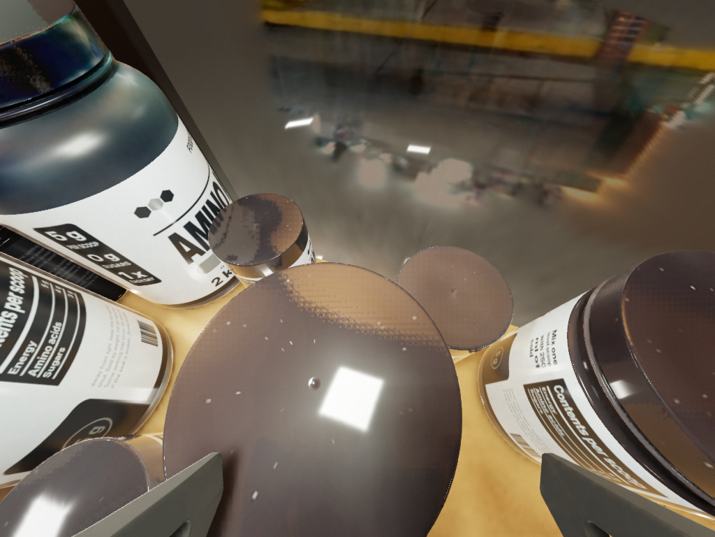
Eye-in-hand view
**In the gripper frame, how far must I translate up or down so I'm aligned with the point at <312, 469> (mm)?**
down: 10

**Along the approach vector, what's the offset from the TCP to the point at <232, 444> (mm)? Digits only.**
16

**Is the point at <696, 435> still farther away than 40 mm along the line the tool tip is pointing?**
no

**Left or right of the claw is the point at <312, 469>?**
left

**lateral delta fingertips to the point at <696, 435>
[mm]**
right: 120

